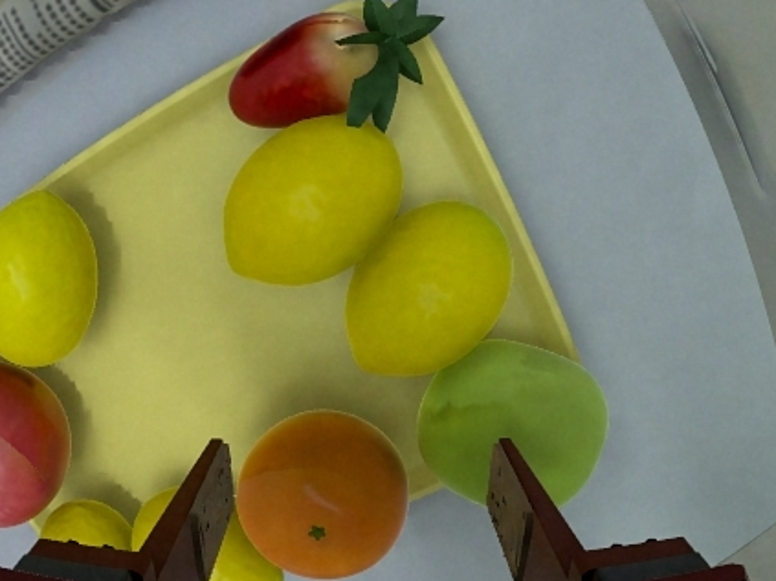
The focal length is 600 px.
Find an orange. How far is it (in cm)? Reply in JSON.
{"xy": [345, 512], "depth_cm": 22.2}
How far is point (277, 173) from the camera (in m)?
0.205
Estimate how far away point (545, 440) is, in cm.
20.0
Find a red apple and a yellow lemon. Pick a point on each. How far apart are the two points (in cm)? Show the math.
Red apple: at (11, 420), depth: about 22.8 cm
Yellow lemon: at (459, 246), depth: about 21.1 cm
Gap across the image: about 20.2 cm
Depth gap = 22.8 - 21.1 = 1.7 cm
Distance = sqrt(gap across the image^2 + depth gap^2) = sqrt(20.2^2 + 1.7^2) = 20.3 cm
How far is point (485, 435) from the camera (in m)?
0.206
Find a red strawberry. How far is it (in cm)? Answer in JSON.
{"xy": [270, 96], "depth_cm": 21.7}
